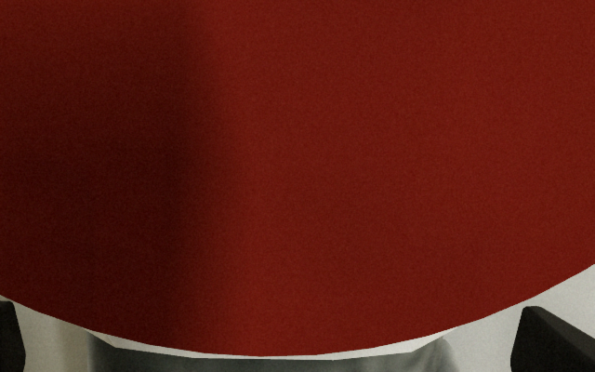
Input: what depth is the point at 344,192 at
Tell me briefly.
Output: The camera is 53 mm from the point at 344,192.
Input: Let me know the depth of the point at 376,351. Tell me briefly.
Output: Roughly 85 mm.
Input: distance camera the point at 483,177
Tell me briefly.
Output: About 53 mm from the camera.
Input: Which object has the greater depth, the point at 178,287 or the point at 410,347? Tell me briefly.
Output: The point at 410,347 is the farther one.
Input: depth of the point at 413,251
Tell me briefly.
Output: The point at 413,251 sits about 54 mm away.
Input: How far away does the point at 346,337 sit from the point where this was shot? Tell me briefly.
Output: Roughly 56 mm.
